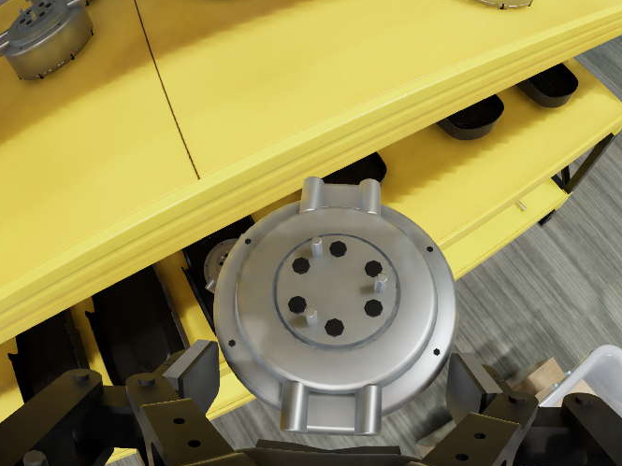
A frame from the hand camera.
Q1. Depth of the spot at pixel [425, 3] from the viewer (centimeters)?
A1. 30.5cm

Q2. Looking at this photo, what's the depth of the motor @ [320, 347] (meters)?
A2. 0.134m

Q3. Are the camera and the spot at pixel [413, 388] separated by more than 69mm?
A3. Yes

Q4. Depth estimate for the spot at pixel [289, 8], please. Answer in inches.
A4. 12.3in

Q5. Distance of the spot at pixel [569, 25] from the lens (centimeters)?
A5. 28.4cm

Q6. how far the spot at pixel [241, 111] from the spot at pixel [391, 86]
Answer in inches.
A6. 4.1in

